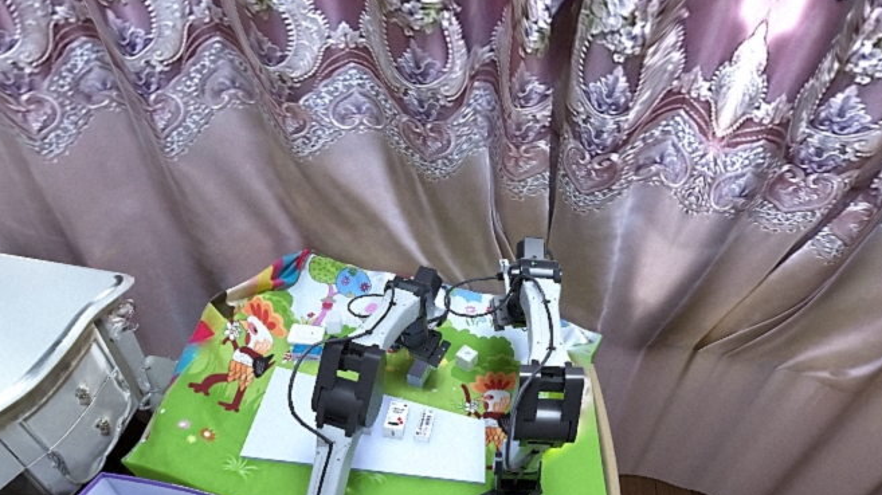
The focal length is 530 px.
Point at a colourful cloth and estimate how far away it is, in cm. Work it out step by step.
Location: (257, 285)
Edges: (228, 305), (280, 275)
Size in pixels = sqrt((280 - 228)^2 + (305 - 275)^2) = 60 px
Real size ≈ 15.8 cm
Distance = focal length * real size / size in pixels = 530 * 15.8 / 60 = 139.6 cm
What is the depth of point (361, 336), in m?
0.815
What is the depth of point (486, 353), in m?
1.343
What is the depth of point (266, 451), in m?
1.076
